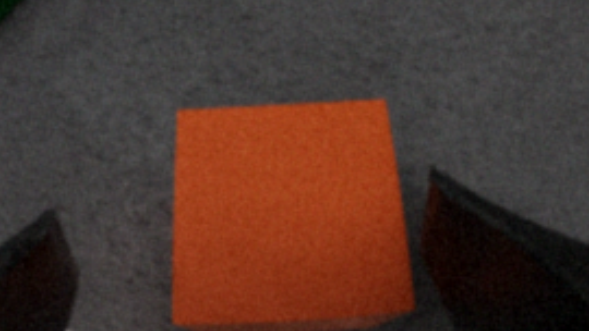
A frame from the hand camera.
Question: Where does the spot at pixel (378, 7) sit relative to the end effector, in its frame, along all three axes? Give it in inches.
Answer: Right by 2.5 inches; up by 0.9 inches; forward by 5.0 inches

